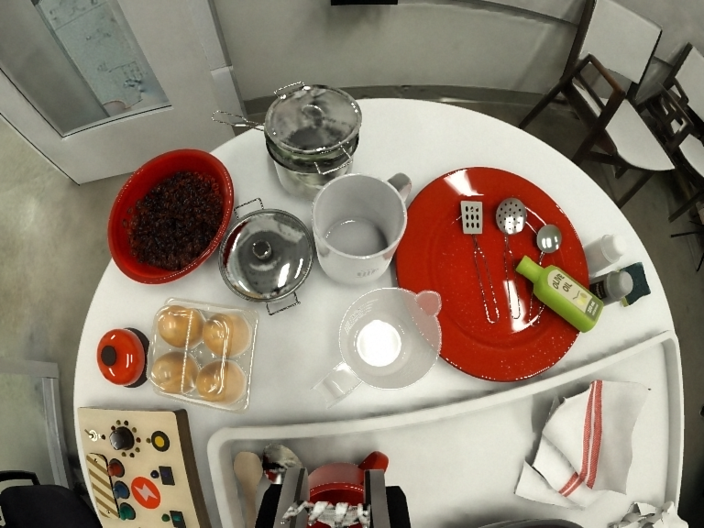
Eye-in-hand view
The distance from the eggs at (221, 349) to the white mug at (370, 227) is 20.4 centimeters.
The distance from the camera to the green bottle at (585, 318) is 29.5 centimeters.
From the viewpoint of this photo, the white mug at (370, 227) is 36.3 centimeters away.
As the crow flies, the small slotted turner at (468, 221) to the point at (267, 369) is 28.1 centimeters.
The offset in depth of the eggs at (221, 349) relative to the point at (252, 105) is -99.5 centimeters.
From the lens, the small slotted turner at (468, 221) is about 36.6 centimeters away.
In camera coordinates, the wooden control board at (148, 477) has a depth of 24.8 centimeters.
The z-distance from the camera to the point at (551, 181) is 40.4 centimeters.
